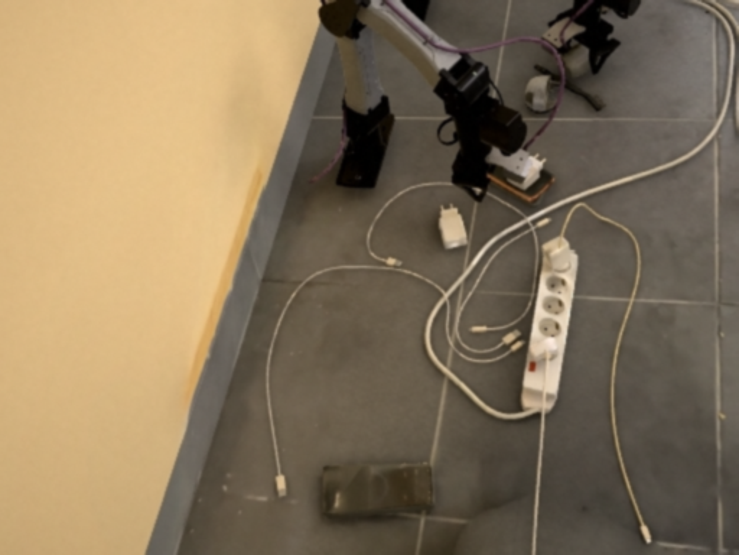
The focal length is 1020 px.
Out of the beige charging cable @ (647, 535) and the white charger plug @ (455, 229), the one further from the camera is the white charger plug.
Between the off-white metal housing @ (540, 94) and the dark phone @ (348, 499), the more distant from the lens is the off-white metal housing.
The thin white charging cable @ (279, 482) lies at roughly 167 cm from the camera.
From the lens, the point at (363, 159) is about 205 cm away.
